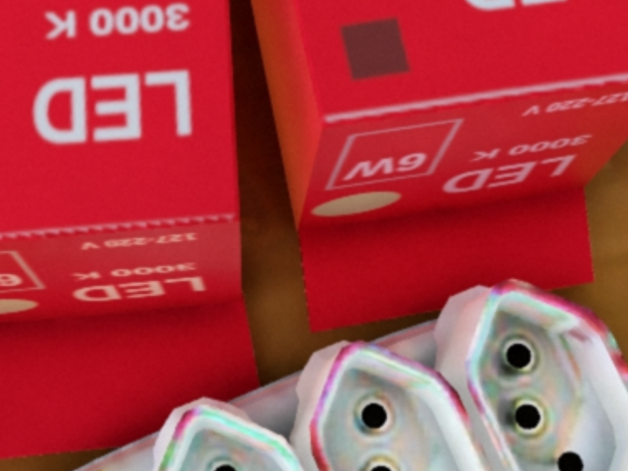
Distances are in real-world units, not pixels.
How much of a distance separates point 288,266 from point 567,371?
0.188 ft

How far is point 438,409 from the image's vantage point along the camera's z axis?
0.198m

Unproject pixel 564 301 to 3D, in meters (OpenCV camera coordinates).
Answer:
(0.039, 0.010, 0.195)

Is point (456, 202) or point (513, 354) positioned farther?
point (456, 202)

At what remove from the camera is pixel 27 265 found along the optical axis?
0.622 feet

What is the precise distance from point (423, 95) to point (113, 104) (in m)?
0.047

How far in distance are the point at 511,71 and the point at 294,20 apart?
0.112 ft

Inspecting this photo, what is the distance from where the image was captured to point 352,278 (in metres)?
0.233

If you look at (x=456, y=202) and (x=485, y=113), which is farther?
(x=456, y=202)

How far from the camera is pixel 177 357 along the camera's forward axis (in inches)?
8.91

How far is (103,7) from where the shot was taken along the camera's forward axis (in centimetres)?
18.5

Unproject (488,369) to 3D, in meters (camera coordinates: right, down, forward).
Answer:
(0.028, 0.022, 0.205)

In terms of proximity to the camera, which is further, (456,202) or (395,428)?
(456,202)

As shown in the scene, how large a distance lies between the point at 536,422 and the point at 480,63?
5.9 cm

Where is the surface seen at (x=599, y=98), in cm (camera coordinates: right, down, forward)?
(4.4, -2.1, 19.3)

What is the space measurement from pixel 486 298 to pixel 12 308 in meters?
0.083

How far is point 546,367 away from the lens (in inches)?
8.08

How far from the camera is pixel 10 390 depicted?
0.223m

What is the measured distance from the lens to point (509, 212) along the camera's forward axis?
0.238m

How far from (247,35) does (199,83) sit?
67 millimetres

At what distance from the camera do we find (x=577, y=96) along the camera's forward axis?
191 mm
